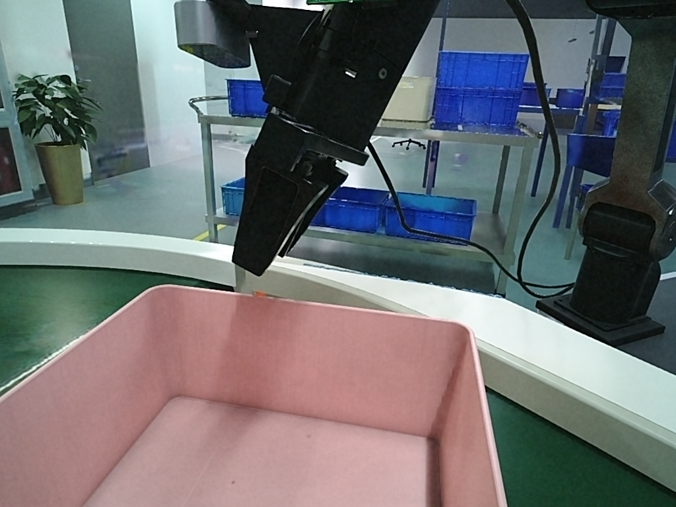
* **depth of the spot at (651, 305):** 62.7 cm
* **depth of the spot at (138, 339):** 30.4 cm
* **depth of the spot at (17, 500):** 21.4 cm
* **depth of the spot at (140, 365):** 30.7 cm
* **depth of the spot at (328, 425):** 32.7 cm
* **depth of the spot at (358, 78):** 23.4 cm
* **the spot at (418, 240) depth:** 200.6 cm
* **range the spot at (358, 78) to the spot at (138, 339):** 22.7 cm
